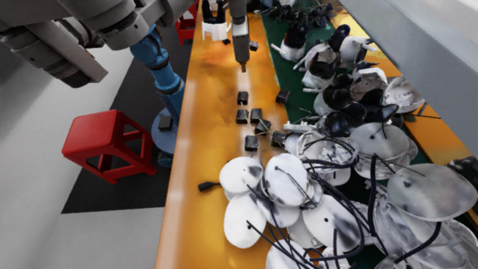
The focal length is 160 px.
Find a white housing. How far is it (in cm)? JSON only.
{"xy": [356, 47], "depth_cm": 64.5}
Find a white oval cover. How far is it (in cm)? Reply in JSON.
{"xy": [283, 194], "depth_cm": 35.5}
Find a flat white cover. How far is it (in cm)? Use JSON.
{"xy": [234, 172], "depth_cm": 44.8}
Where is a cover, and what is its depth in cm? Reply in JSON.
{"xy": [455, 194], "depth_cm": 24.7}
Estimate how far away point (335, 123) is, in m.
0.48
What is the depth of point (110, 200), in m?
1.22
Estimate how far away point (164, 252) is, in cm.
41.9
